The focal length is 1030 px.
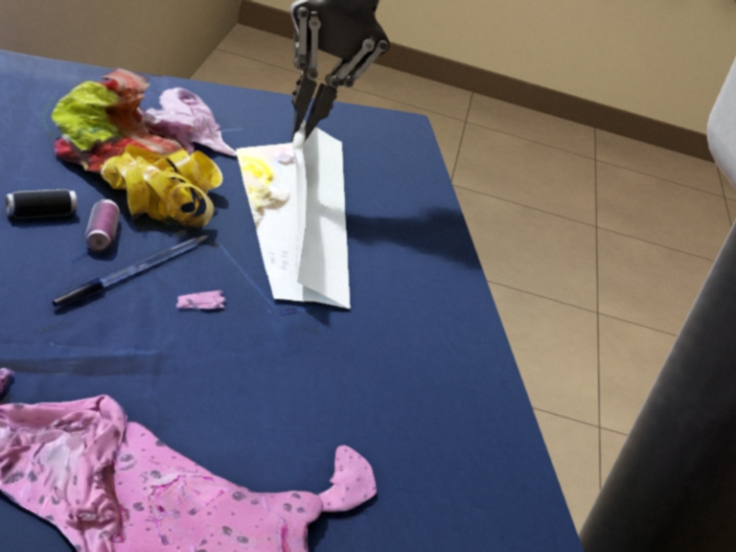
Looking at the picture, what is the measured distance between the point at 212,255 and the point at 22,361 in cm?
20.5

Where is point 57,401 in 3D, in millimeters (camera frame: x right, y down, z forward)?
(-214, 86, 718)

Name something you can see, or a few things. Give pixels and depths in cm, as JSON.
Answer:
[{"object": "small pink scrap", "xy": [184, 301], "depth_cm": 83.3}, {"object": "pink thread spool", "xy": [101, 215], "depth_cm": 87.0}, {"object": "yellow measuring tape", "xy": [164, 201], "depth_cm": 89.7}, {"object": "white paper", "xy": [296, 240], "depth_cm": 93.7}]

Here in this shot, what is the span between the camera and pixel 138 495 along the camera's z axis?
65.5 centimetres

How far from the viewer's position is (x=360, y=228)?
98.3cm

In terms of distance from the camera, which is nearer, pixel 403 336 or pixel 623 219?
pixel 403 336

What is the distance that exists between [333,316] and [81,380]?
0.712 feet

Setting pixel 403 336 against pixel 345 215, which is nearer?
pixel 403 336

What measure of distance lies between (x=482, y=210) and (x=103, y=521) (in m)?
2.054

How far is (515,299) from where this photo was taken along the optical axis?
2.319 metres

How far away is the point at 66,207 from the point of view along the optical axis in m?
0.882

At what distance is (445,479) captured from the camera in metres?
0.736

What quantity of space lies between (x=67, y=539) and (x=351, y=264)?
1.263ft

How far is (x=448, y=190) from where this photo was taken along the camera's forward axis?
1081mm

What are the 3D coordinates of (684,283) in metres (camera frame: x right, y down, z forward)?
(0.795, 0.018, 2.545)

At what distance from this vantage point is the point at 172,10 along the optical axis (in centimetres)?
253.7

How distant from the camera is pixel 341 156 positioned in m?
1.083

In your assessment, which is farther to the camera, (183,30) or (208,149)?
(183,30)
